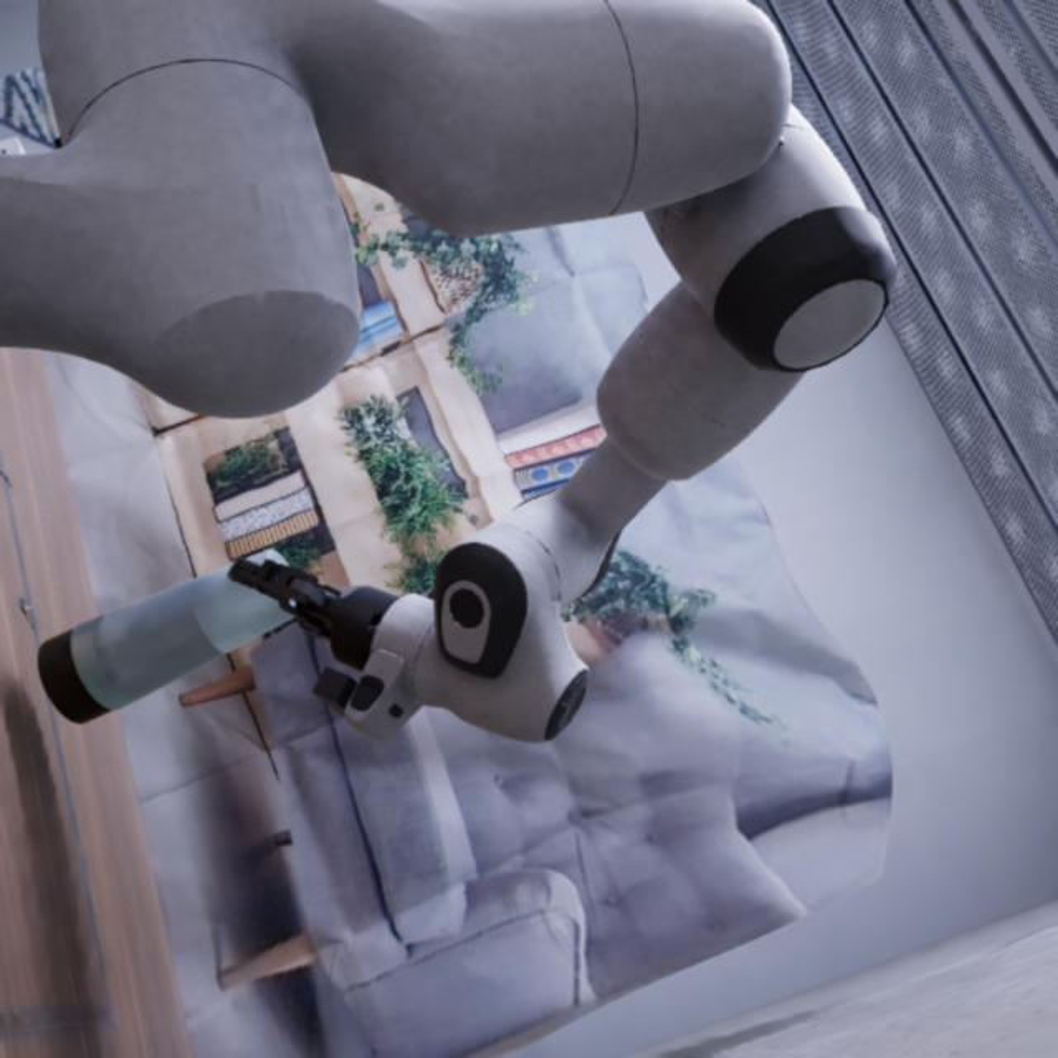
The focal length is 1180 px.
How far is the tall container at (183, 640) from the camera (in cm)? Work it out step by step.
True span ≈ 8.1 cm
Opposite edges: (159, 591), (198, 669)
Apparent span = sqrt((198 - 159)^2 + (669 - 591)^2) = 87 px
Distance from the camera = focal length * true span / apparent span = 1180 * 8.1 / 87 = 109.9 cm
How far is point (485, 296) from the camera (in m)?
1.69
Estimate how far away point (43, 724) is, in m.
1.18
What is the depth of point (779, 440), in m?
2.42
